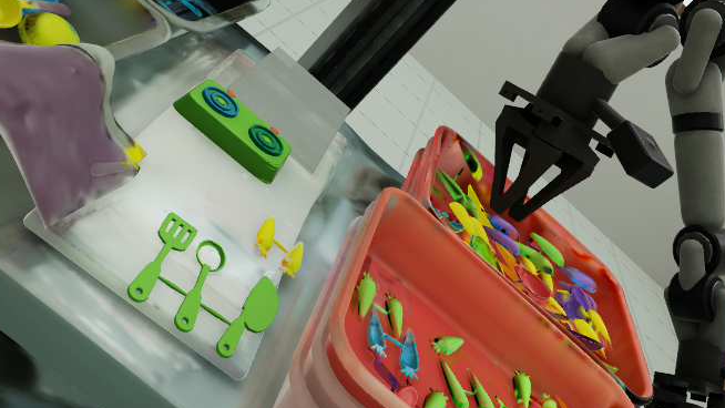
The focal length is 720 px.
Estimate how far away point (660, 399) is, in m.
0.811
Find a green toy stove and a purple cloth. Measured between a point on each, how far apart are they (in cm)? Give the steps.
Green toy stove: at (257, 157), depth ≈ 52.7 cm
Purple cloth: at (67, 153), depth ≈ 36.9 cm
Gap across the image ≈ 5.7 cm
Depth gap = 52.7 − 36.9 = 15.8 cm
Total distance = √(gap across the image² + depth gap²) = √(5.7² + 15.8²) = 16.8 cm
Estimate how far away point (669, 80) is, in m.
0.942
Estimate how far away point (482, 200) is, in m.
0.738
